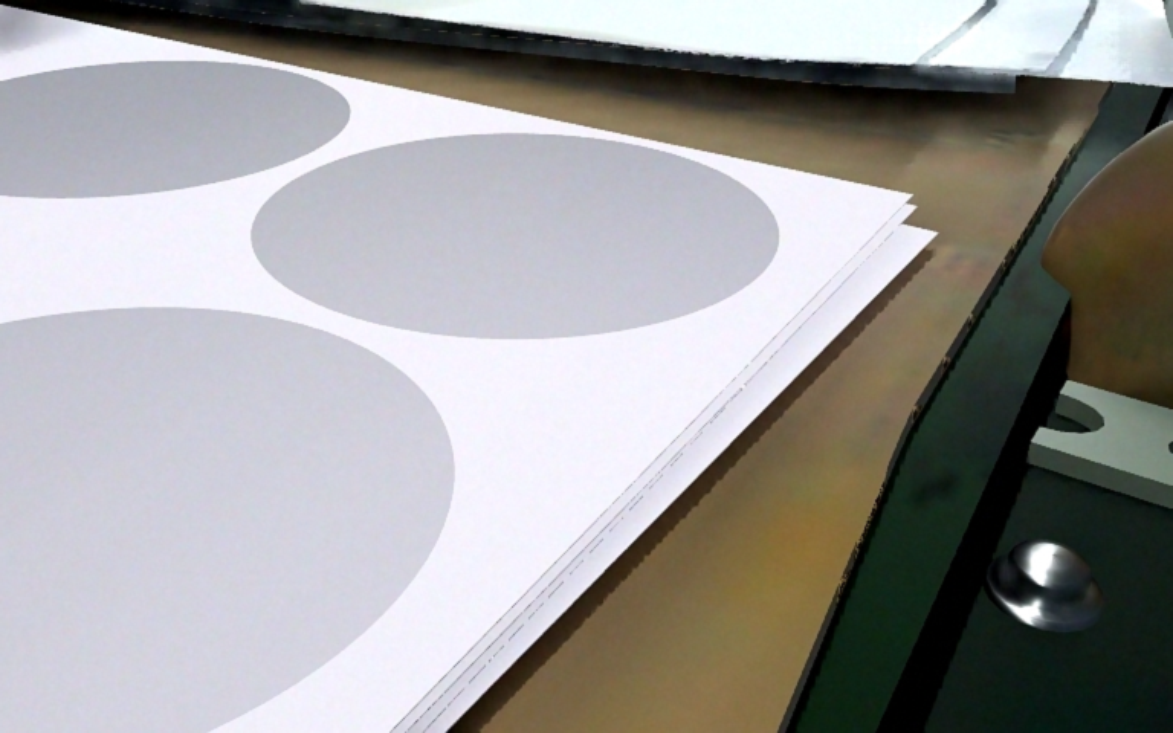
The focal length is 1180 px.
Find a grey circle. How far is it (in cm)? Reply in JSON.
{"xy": [465, 271], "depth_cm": 17.3}
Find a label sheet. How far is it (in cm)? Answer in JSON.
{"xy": [535, 463], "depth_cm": 13.1}
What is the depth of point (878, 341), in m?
0.174
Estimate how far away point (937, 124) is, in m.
0.264
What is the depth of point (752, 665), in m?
0.115
